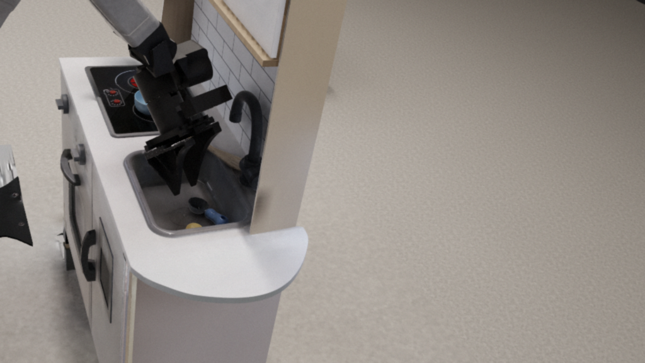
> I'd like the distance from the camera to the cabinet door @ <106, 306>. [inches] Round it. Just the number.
46
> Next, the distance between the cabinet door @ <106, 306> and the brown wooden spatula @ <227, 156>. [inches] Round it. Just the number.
13
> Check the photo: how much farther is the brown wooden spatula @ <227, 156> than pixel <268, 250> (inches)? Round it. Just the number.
7
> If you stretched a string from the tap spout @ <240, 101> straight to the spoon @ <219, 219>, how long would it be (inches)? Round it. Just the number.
8
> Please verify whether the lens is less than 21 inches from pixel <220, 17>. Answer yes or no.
no
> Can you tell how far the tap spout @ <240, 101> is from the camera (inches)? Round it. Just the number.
47
